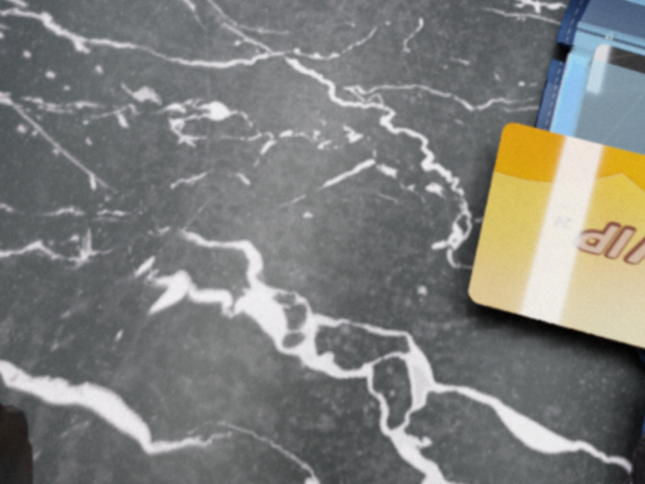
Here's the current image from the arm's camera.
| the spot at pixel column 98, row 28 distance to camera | 0.22 meters. |
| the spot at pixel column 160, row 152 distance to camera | 0.21 meters. |
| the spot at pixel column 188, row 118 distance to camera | 0.22 meters. |
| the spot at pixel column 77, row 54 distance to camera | 0.22 meters. |
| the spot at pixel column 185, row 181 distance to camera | 0.21 meters. |
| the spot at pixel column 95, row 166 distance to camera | 0.21 meters. |
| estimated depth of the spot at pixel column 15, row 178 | 0.21 meters. |
